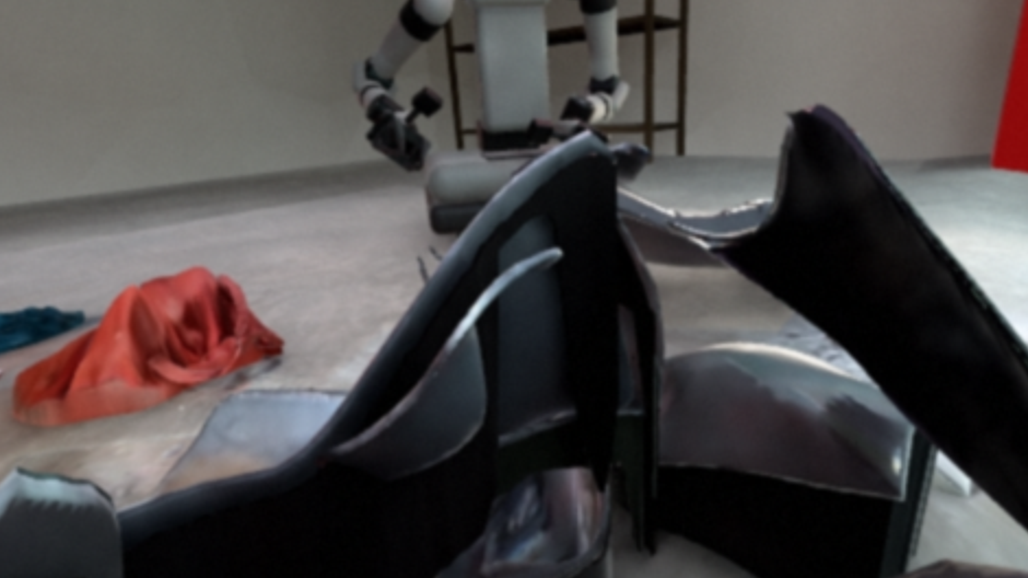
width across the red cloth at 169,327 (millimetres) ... 128
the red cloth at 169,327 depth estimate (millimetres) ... 640
